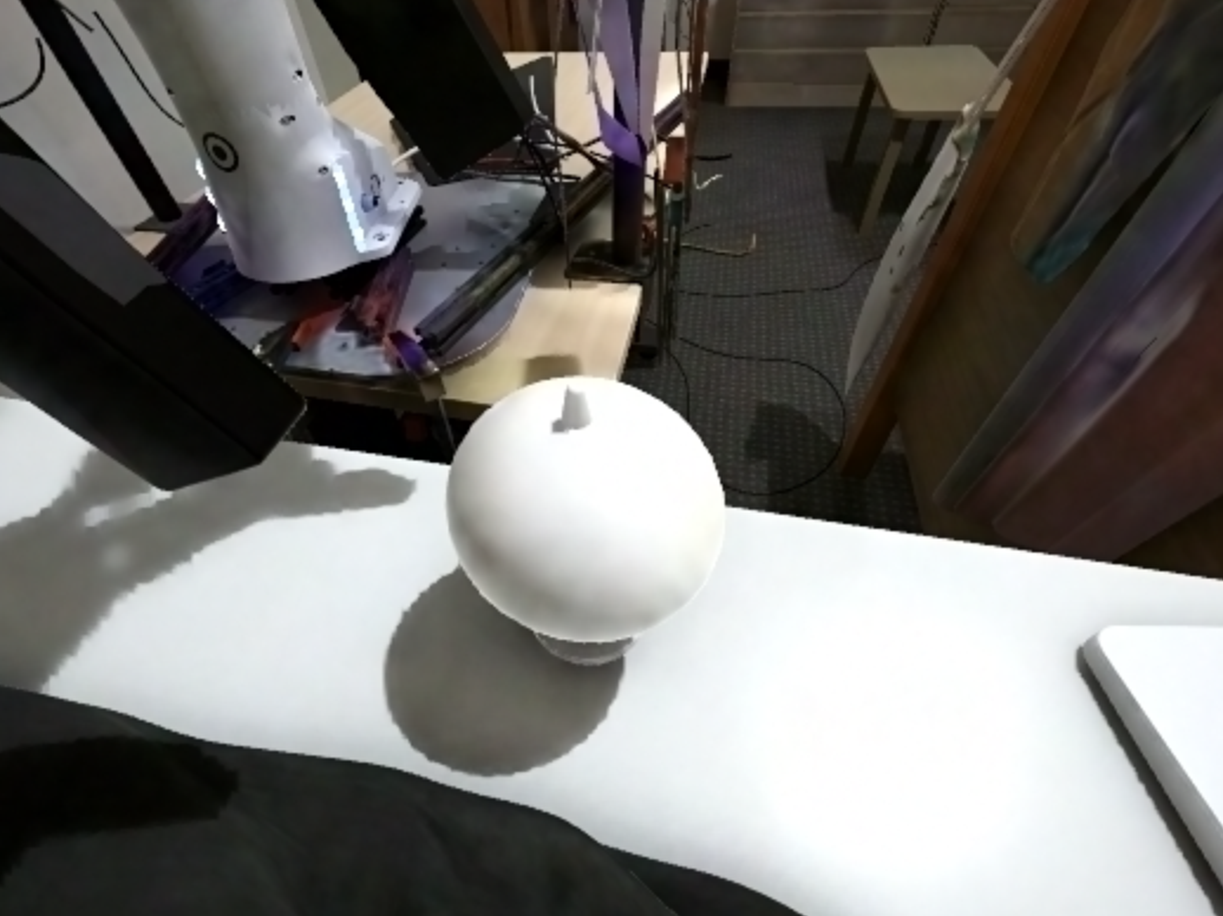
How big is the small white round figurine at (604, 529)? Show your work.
True size: about 4.4 cm
Edge pixels: (486, 411), (684, 609)
Size in the image = sqrt((684 - 486)^2 + (609 - 411)^2) = 280 px
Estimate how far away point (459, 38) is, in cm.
9.1
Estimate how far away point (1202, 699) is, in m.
0.101
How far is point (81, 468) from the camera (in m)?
0.171
